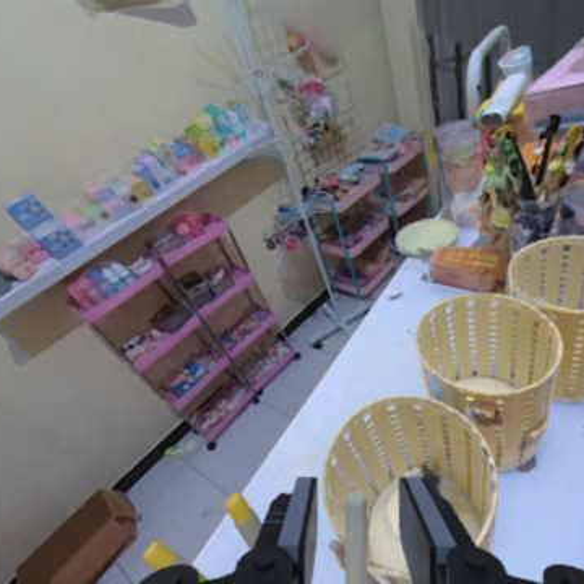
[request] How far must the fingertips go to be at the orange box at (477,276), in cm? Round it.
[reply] 31 cm
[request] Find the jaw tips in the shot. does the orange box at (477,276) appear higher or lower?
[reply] Higher
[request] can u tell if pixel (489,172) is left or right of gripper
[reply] Right
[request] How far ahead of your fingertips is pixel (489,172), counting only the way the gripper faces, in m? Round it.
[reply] 0.17 m
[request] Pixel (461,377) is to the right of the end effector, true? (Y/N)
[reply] Y
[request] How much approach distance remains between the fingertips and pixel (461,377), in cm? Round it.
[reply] 19 cm
